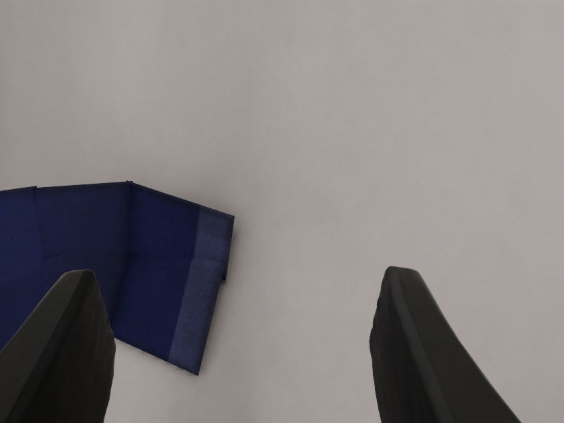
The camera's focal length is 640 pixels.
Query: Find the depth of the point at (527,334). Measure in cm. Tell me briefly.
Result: It's 33.0 cm away.
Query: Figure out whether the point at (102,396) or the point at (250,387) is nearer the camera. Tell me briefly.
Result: I'd say the point at (102,396).
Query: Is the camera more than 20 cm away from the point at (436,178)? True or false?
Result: True.
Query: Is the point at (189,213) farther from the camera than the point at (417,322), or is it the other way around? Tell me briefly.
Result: The point at (189,213) lies farther out.
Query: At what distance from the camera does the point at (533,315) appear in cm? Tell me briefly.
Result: The point at (533,315) sits about 33.0 cm away.
